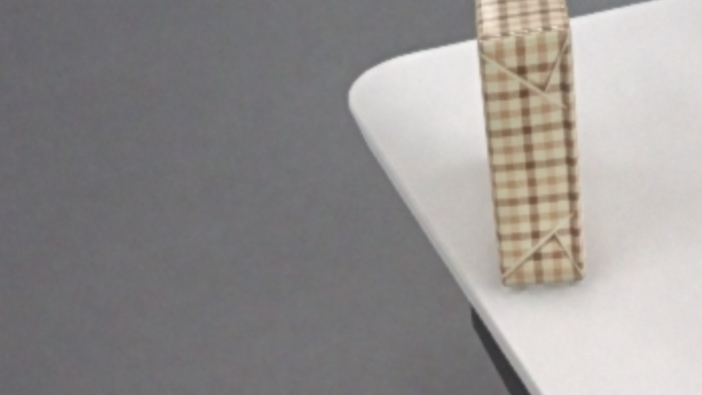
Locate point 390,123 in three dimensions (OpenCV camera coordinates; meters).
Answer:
(0.017, -0.032, 0.728)

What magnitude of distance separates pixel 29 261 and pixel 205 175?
0.969ft

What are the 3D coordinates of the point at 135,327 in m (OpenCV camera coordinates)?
(-0.266, 0.161, 2.090)

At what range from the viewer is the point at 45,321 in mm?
2126

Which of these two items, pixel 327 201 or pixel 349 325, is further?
pixel 327 201

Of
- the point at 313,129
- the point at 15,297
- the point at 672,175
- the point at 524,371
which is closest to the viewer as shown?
the point at 524,371

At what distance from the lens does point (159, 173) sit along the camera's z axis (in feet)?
8.008

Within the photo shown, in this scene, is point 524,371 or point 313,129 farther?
point 313,129

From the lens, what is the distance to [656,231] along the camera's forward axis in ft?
2.060

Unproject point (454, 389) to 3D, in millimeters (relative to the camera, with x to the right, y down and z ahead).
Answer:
(117, 218, 1899)

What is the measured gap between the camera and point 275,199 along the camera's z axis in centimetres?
233.3

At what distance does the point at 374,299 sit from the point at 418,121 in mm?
1364

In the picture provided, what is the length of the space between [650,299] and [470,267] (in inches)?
2.75

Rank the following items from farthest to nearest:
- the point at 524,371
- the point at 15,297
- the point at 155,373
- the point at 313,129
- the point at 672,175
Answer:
1. the point at 313,129
2. the point at 15,297
3. the point at 155,373
4. the point at 672,175
5. the point at 524,371

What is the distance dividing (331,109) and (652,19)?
177.8 cm

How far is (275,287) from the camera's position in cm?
213.2

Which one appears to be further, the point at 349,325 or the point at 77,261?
the point at 77,261

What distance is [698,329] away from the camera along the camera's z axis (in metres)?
0.571

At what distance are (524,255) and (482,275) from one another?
25 millimetres

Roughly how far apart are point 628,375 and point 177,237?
68.89 inches

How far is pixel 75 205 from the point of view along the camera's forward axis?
2.385 meters

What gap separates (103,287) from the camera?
7.157 ft

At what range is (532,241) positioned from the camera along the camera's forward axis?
23.35 inches
